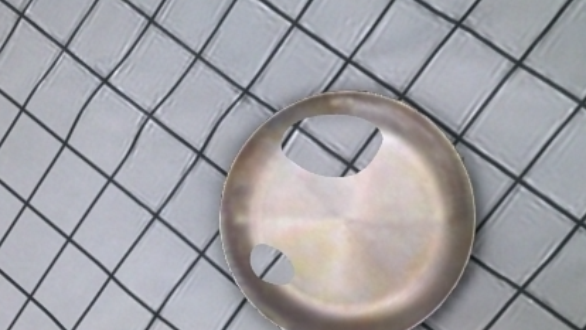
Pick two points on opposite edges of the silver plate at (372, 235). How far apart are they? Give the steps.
True size ≈ 14.0 cm
Edge pixels: (219, 218), (475, 218)
Size in pixels = 475 − 219 = 256 px
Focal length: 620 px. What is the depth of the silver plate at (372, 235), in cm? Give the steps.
Depth = focal length × true size ÷ size in pixels = 620 × 14.0 ÷ 256 = 33.9 cm
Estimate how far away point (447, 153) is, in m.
0.33
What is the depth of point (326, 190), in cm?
35.0
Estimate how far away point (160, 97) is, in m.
0.37
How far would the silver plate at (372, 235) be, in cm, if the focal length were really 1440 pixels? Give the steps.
Depth = focal length × true size ÷ size in pixels = 1440 × 14.0 ÷ 256 = 78.8 cm
